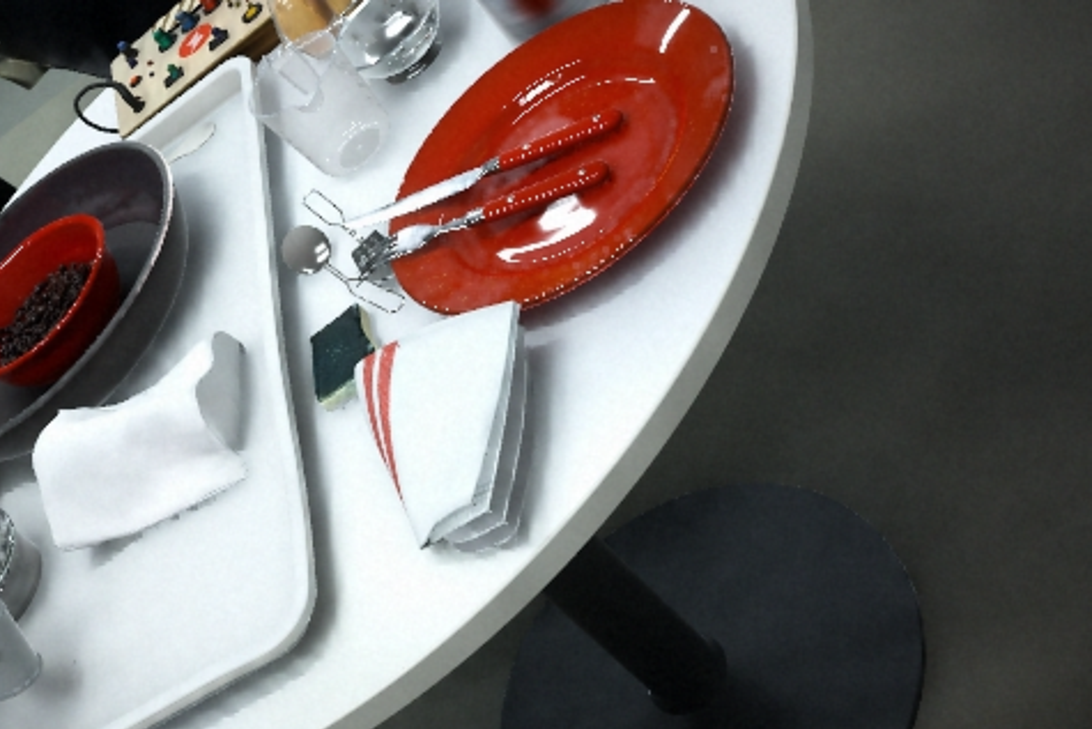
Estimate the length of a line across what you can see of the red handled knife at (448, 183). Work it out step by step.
Actual span ≈ 21.1 cm
Endpoints: (344, 225), (622, 115)
Span in the image = √((622 - 344)² + (225 - 115)²) = 299 px
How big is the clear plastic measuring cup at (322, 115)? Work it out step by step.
Actual span ≈ 11.0 cm
Endpoints: (276, 53), (361, 167)
Span in the image = √((361 - 276)² + (167 - 53)²) = 142 px
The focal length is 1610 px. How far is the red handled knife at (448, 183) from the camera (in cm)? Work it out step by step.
Depth = focal length · actual span / span in the image = 1610 · 21.1 / 299 = 113.6 cm
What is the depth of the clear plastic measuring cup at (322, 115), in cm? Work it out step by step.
Depth = focal length · actual span / span in the image = 1610 · 11.0 / 142 = 124.7 cm
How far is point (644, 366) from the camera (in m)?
0.901
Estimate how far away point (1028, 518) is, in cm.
153.8
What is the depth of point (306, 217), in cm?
122.2
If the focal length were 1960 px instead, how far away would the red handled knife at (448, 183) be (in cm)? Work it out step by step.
Depth = focal length · actual span / span in the image = 1960 · 21.1 / 299 = 138.3 cm
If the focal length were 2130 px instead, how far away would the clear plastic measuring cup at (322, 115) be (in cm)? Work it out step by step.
Depth = focal length · actual span / span in the image = 2130 · 11.0 / 142 = 165.0 cm
